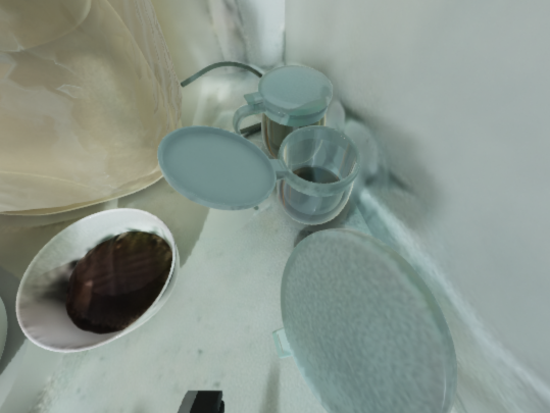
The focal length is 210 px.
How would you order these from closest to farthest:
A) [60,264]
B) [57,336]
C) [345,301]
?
[345,301]
[57,336]
[60,264]

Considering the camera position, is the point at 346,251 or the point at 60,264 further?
the point at 60,264

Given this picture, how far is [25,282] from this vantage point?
18.3 cm

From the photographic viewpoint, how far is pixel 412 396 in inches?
2.40

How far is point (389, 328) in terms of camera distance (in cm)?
6.8

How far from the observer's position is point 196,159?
0.169 m

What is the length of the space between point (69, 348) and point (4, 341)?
0.376 ft

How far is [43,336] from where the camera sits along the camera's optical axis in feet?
0.543

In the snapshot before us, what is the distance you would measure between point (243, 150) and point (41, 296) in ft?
0.671

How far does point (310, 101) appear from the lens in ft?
0.768

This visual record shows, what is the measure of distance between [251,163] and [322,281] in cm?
12.6

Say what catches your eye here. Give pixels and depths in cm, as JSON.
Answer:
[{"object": "clear teal-lidded jar", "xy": [225, 177], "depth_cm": 16.8}, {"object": "seasoning jar", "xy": [358, 369], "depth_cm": 7.7}, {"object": "dark cord", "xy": [203, 70], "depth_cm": 37.9}]

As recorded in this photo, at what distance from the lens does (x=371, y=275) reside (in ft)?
0.245

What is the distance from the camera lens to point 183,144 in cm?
17.3

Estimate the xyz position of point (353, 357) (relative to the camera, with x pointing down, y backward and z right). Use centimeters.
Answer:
(6.0, -7.9, 3.2)

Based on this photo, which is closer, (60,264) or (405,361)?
(405,361)

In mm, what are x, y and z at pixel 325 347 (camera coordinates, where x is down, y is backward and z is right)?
(64, -92, 24)

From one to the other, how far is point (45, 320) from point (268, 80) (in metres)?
0.301
